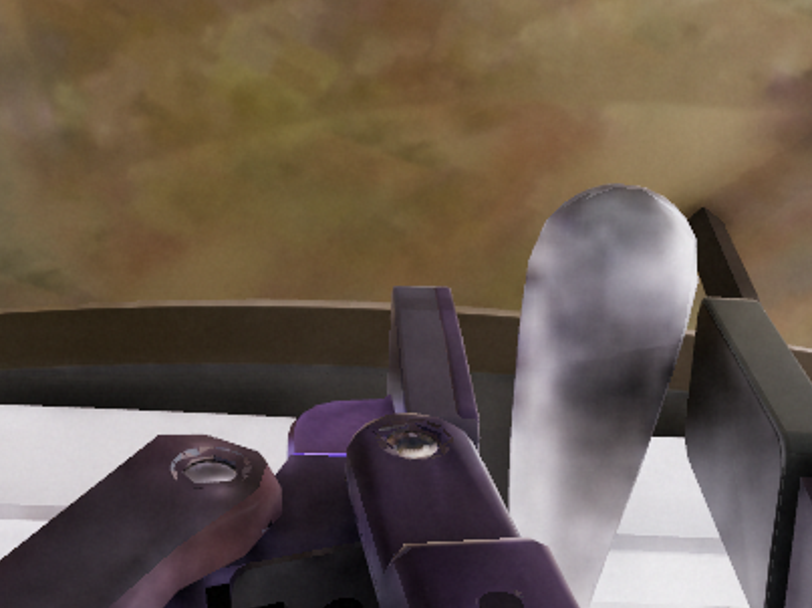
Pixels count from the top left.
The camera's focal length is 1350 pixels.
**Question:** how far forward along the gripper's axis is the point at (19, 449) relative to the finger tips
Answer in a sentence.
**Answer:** Measured along the approach axis, the fingertips are short of the point at (19, 449) by 2.6 cm.

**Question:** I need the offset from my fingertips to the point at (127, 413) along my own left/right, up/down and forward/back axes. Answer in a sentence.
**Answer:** In gripper coordinates, the offset from the fingertips to the point at (127, 413) is 6.2 cm to the left, 2.7 cm down and 3.7 cm forward.

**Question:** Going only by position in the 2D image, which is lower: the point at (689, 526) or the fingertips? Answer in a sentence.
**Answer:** In the 2D image, the point at (689, 526) appears lower than the fingertips.

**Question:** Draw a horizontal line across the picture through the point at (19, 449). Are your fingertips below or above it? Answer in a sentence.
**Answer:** In the picture, the fingertips are above the point at (19, 449).

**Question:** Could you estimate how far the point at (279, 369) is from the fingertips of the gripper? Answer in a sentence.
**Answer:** Right now, the point at (279, 369) is 6.3 cm from the gripper tips.

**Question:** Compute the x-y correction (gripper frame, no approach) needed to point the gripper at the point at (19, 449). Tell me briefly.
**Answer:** Go 7.7 cm to the left and 2.8 cm down.

